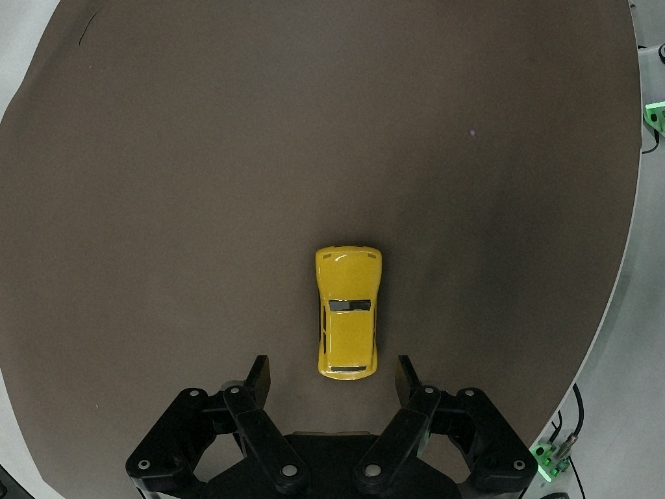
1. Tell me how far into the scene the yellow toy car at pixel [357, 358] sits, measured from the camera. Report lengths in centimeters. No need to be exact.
approximately 20 centimetres
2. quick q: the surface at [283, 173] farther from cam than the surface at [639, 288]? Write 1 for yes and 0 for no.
0
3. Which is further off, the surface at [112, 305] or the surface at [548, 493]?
the surface at [548, 493]
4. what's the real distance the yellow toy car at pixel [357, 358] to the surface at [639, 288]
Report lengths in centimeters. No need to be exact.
approximately 97 centimetres
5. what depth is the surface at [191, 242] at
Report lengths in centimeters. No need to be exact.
approximately 22 centimetres
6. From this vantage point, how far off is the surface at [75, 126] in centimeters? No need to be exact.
approximately 20 centimetres
